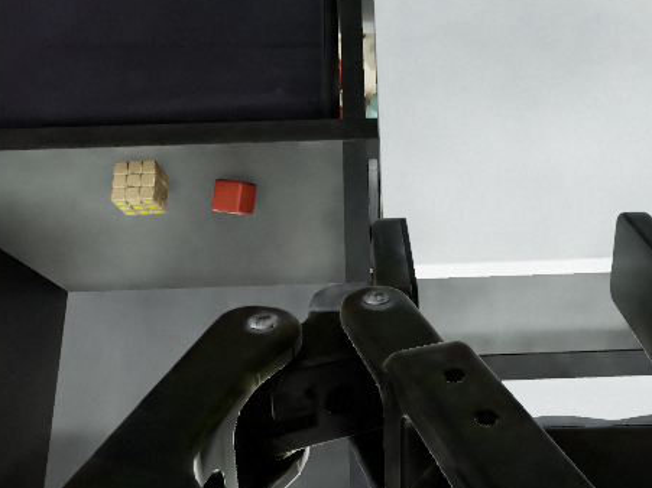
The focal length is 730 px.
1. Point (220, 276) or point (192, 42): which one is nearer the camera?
Point (192, 42) is closer to the camera.
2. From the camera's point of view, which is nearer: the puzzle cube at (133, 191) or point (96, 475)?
Point (96, 475) is in front.
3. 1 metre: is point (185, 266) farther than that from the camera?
no
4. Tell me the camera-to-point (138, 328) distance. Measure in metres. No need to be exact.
Maybe 0.87 metres.
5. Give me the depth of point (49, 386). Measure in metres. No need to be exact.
It's roughly 0.83 metres from the lens.
